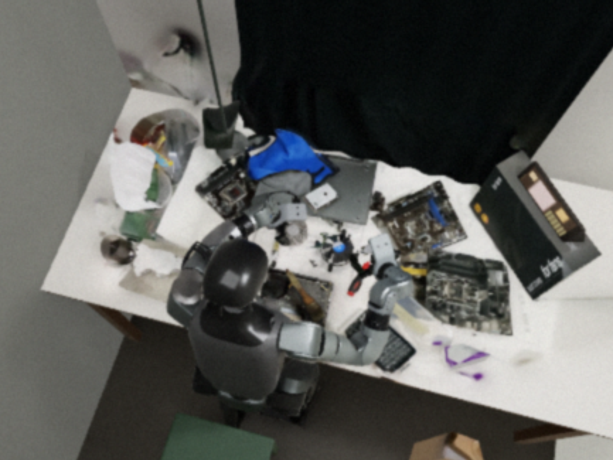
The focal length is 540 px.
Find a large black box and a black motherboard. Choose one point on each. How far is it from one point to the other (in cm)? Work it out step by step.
Large black box: at (528, 254), depth ≈ 144.1 cm
Black motherboard: at (412, 222), depth ≈ 159.1 cm
Gap across the image ≈ 29.3 cm
Depth gap = 159.1 - 144.1 = 15.0 cm
Total distance = sqrt(gap across the image^2 + depth gap^2) = sqrt(29.3^2 + 15.0^2) = 32.9 cm
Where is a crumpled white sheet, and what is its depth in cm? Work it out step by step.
Position in the image: (164, 261)
Opposite edges: (136, 258), (173, 268)
Apparent size = sqrt((173 - 136)^2 + (268 - 258)^2) = 38 px
Real size ≈ 11.1 cm
Distance = focal length * real size / apparent size = 540 * 11.1 / 38 = 157.7 cm
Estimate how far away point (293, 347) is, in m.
1.118
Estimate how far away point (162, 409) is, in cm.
214.0
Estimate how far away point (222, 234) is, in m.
1.298
